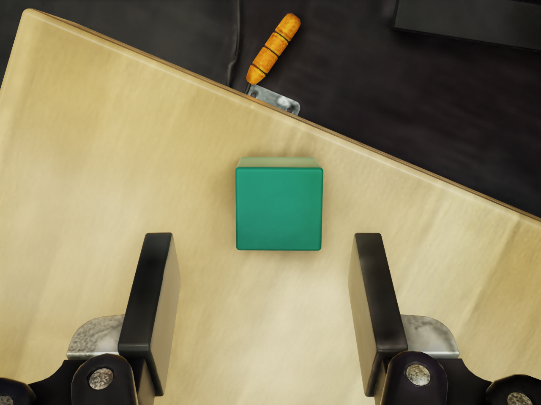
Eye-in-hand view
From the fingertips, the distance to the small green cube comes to 0.014 m.
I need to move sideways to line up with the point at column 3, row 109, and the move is 0.087 m left.
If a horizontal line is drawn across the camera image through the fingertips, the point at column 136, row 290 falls below it.
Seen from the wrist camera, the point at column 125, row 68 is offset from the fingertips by 0.045 m left.
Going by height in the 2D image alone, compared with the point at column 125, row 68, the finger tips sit lower.
